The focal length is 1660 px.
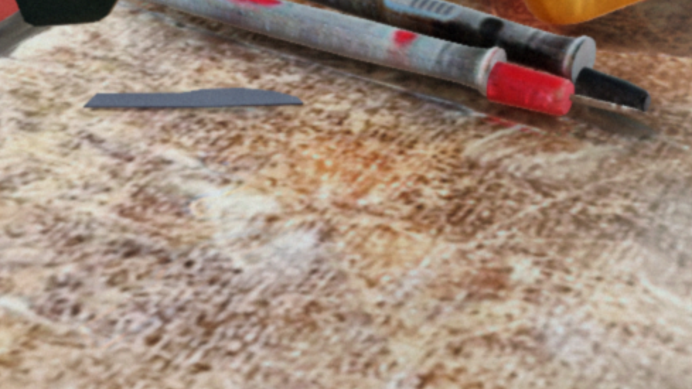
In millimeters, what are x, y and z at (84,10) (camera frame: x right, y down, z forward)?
(-36, -25, 227)

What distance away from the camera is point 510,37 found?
380 millimetres

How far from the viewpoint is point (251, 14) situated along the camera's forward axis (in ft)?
1.308

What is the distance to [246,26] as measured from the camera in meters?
0.401

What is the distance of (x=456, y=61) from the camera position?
1.238ft

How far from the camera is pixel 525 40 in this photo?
37.9cm

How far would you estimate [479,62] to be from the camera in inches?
14.75

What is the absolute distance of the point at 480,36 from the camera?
0.384m

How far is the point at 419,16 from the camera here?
1.284ft

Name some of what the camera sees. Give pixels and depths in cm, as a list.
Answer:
- small grey blade [220, 94]: 37.6 cm
- red tipped grey probe [372, 48]: 38.6 cm
